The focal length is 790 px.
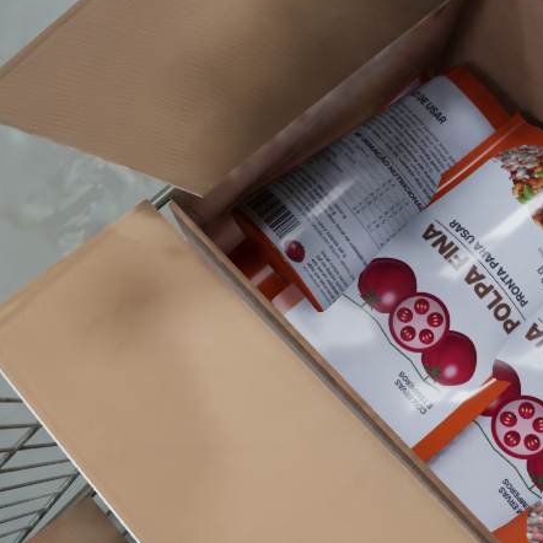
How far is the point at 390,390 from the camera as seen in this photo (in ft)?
1.32

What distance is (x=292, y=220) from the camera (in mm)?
408

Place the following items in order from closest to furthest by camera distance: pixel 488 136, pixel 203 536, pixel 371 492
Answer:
1. pixel 203 536
2. pixel 371 492
3. pixel 488 136

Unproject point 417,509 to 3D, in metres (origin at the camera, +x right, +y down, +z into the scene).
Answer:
(0.058, 0.094, 0.317)

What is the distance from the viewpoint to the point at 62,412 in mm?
299

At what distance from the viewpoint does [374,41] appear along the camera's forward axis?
0.34m

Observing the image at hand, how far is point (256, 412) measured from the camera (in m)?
0.32

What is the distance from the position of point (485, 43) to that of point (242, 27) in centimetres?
15.3

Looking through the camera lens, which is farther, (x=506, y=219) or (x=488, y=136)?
(x=488, y=136)

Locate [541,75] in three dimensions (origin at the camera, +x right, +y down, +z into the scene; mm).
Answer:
(141, -102, 405)

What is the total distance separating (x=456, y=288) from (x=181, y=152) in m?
0.16

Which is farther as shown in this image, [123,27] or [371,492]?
[123,27]

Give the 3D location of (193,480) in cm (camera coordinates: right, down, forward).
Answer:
(-2.9, 7.8, 29.9)

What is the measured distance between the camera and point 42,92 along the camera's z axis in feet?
1.09

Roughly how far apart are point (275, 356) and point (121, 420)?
0.07 m

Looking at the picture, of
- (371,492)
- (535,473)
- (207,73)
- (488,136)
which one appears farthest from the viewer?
(488,136)

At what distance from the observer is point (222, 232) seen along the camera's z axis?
45.4 cm

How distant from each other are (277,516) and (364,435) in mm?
51

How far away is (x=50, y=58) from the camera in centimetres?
33.6

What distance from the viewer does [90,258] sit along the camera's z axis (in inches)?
13.24

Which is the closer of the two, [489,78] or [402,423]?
[402,423]

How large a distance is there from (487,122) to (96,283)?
23.5 cm

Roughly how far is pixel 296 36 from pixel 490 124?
0.14 meters
